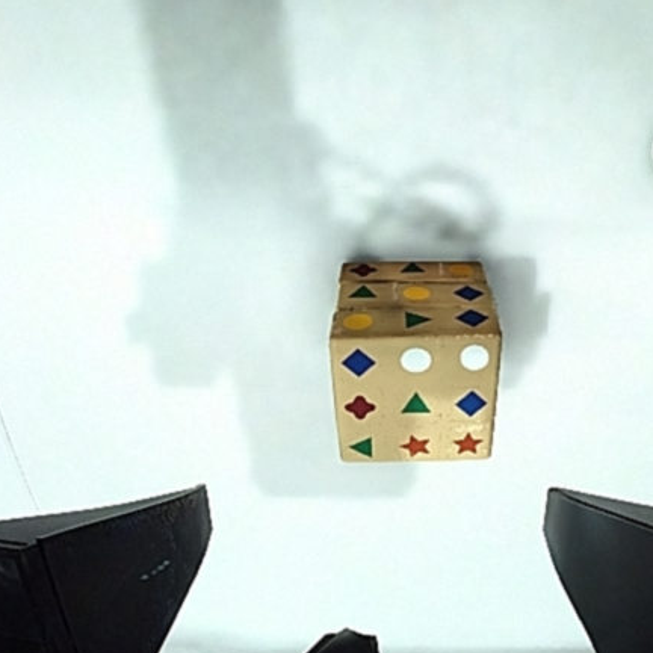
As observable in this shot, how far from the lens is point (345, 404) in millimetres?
209

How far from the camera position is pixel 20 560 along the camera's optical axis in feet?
0.261

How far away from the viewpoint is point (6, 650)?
3.10 inches

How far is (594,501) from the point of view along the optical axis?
120 mm

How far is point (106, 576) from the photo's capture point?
3.93 inches

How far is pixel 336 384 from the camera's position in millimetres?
205

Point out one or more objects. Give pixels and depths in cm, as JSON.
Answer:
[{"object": "wooden cube", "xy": [399, 402], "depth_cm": 20.7}]

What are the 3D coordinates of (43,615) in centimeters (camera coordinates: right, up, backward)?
(-4.6, -4.6, -8.2)

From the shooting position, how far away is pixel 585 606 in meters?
0.113

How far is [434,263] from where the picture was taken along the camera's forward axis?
236 mm

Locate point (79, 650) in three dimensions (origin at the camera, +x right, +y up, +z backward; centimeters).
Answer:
(-4.4, -5.6, -8.8)
